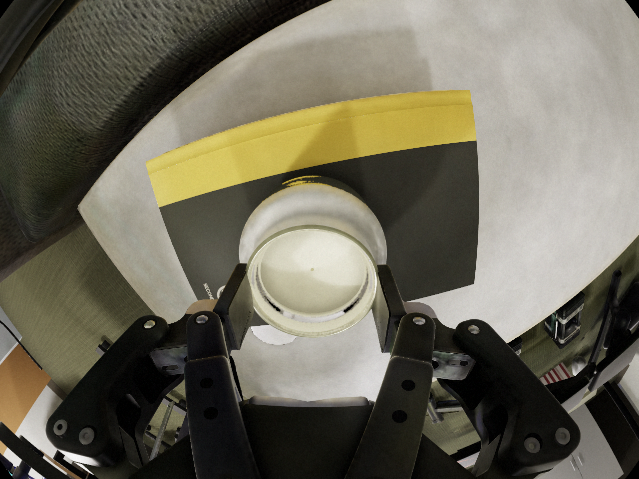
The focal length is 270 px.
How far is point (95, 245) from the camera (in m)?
0.784
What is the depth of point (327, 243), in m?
0.126
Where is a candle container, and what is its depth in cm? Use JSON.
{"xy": [311, 232], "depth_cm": 12.3}
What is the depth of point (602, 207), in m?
0.261
